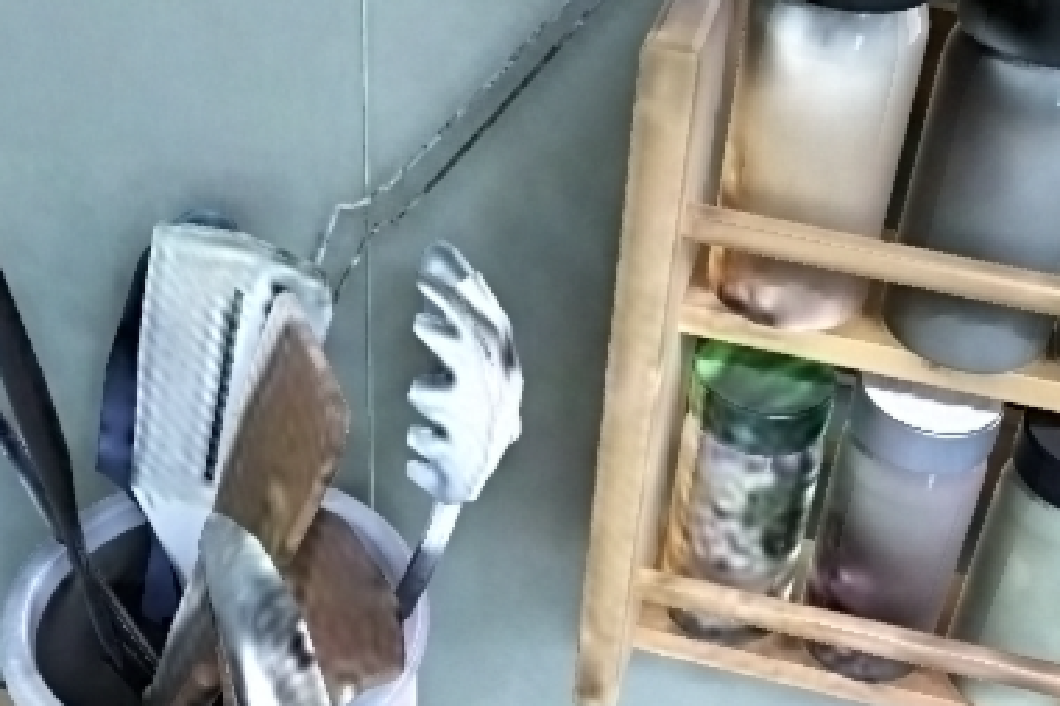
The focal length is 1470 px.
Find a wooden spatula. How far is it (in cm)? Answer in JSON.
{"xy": [274, 486], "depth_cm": 42.4}
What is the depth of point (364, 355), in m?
0.526
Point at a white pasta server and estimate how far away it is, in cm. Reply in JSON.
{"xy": [470, 453], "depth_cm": 41.8}
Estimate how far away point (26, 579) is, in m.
0.504
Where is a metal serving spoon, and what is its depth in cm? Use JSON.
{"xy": [252, 648], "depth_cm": 34.1}
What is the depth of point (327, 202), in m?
0.489
